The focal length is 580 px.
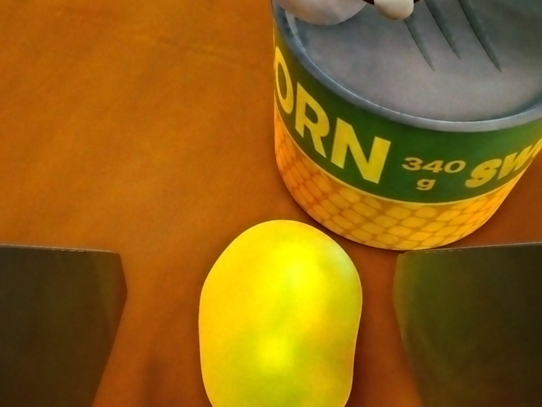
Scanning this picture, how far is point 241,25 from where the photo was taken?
0.612ft

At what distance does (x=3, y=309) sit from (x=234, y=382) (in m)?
0.049

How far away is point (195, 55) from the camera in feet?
0.592

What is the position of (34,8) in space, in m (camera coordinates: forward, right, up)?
(0.191, -0.078, 0.064)

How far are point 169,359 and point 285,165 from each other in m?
0.055

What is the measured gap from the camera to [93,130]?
0.549 feet

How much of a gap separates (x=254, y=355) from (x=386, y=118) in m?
0.049

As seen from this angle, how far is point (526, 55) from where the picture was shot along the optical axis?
11.5 centimetres

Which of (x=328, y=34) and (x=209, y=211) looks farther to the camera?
(x=209, y=211)

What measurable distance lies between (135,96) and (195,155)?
2.9cm

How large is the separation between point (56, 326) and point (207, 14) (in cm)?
13.2

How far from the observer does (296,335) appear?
0.106 m

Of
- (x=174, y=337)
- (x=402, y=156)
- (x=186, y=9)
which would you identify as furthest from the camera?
(x=186, y=9)

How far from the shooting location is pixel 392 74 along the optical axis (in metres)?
0.113

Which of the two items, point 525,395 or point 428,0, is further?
point 428,0

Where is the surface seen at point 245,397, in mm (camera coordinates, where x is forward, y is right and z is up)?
(106, -5, -35)

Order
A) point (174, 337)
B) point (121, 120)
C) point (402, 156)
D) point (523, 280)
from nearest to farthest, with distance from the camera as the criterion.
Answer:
point (523, 280) → point (402, 156) → point (174, 337) → point (121, 120)

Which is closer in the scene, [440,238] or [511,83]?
[511,83]

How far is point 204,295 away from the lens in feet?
0.392

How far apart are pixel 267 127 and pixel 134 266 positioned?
5.5cm

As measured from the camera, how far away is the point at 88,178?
16.0 cm

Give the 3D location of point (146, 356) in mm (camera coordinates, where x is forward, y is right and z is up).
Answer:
(136, -29, -36)

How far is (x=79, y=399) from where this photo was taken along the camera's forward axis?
9.5cm
